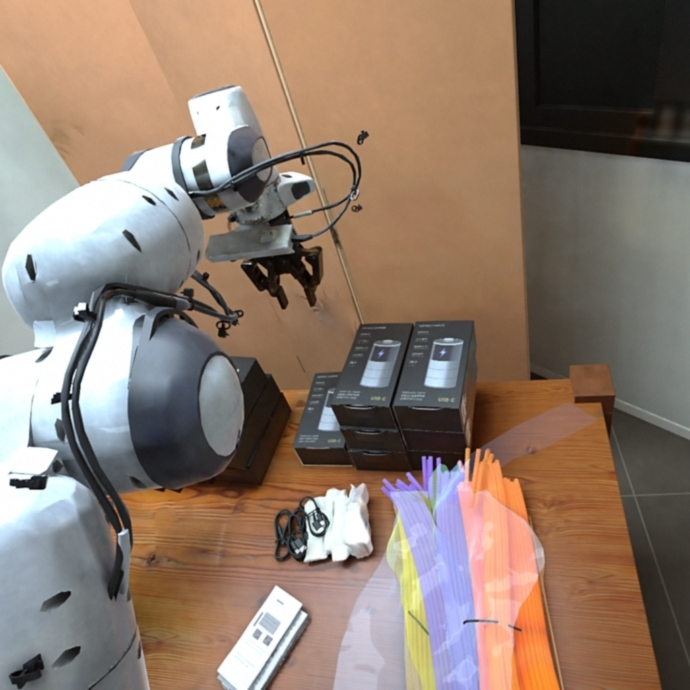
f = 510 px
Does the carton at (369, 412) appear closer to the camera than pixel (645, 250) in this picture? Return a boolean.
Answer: True
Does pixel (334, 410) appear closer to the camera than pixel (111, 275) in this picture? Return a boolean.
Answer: False
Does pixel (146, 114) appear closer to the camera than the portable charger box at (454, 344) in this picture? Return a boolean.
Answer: False
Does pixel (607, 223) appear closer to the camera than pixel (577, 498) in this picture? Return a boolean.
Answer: False
